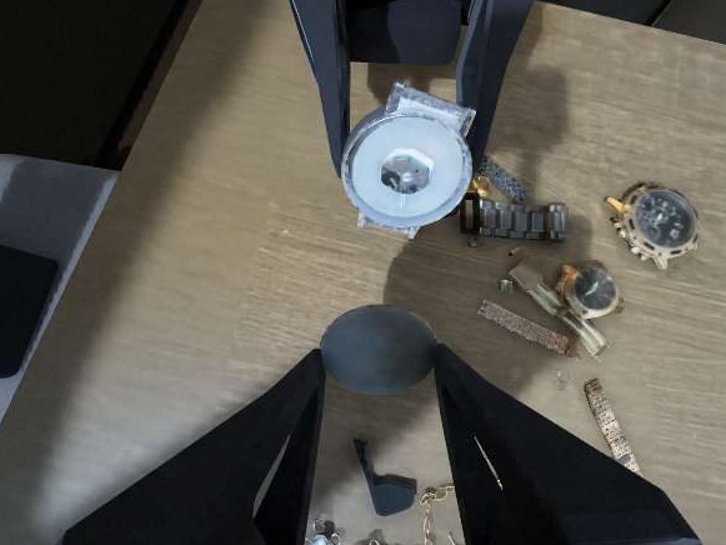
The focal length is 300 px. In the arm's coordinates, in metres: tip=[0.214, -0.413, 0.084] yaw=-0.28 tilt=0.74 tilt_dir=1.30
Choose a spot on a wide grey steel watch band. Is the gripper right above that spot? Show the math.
Wide grey steel watch band: at (516, 226)
Where the gripper would land: (381, 356)
Error right in the image ≈ 0.088 m
Error up in the image ≈ 0.075 m
Image right, in the arm's axes = (cos(yaw), sin(yaw)) = (cos(-0.28), sin(-0.28)) = (0.961, -0.276)
Image up, in the arm's axes = (-sin(yaw), cos(yaw)) = (0.276, 0.961)
Move = error right * image right + error up * image up = 0.088 * (0.961, -0.276) + 0.075 * (0.276, 0.961) = (0.105, 0.048) m
Target = tip + move = (0.214, -0.413) + (0.105, 0.048) = (0.319, -0.365) m
Distance to move = sqrt(0.105^2 + 0.048^2) = 0.115 m
Lined up (within 0.02 m)? 0.115 >= 0.02, so no
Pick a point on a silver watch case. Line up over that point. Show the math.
Silver watch case: at (411, 101)
Where the gripper would land: (381, 356)
Error right in the image ≈ 0.013 m
Error up in the image ≈ 0.074 m
Image right, in the arm's axes = (cos(yaw), sin(yaw)) = (cos(-0.28), sin(-0.28)) = (0.961, -0.276)
Image up, in the arm's axes = (-sin(yaw), cos(yaw)) = (0.276, 0.961)
Move = error right * image right + error up * image up = 0.013 * (0.961, -0.276) + 0.074 * (0.276, 0.961) = (0.033, 0.068) m
Target = tip + move = (0.214, -0.413) + (0.033, 0.068) = (0.247, -0.345) m
Distance to move = sqrt(0.033^2 + 0.068^2) = 0.076 m
Lined up to begin with (within 0.02 m)? 0.076 >= 0.02, so no
